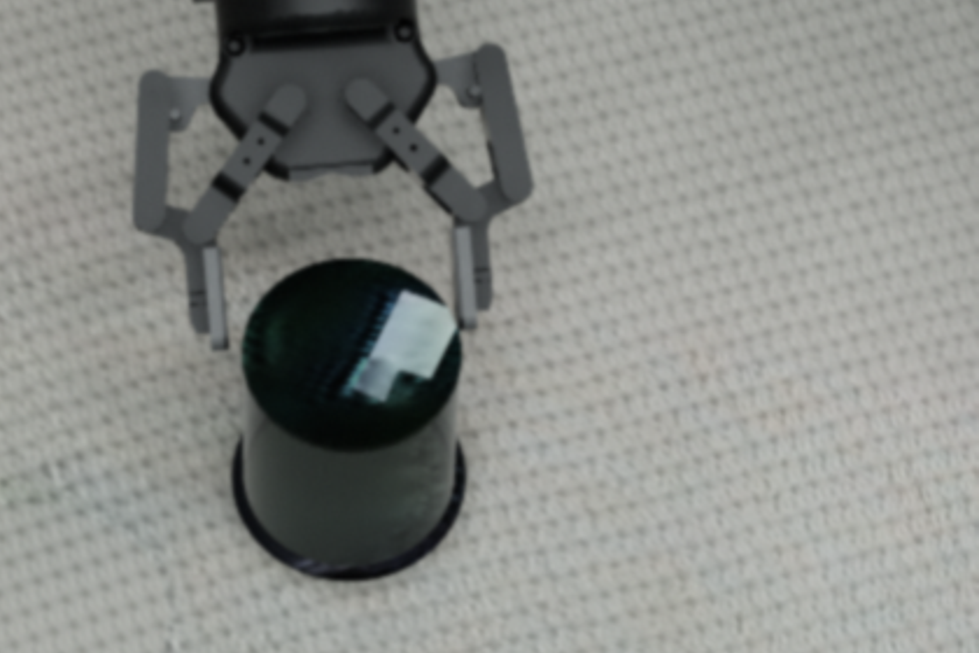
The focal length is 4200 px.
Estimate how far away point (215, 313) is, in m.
1.544
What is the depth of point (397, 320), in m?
1.551
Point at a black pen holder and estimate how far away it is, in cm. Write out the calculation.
Location: (381, 374)
Opposite edges: (348, 259), (348, 580)
Size in pixels = 580 - 259 = 321 px
Physical size ≈ 12.8 cm
Distance = focal length · physical size / size in pixels = 4200 · 12.8 / 321 = 167.5 cm
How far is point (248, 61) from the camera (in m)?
1.547
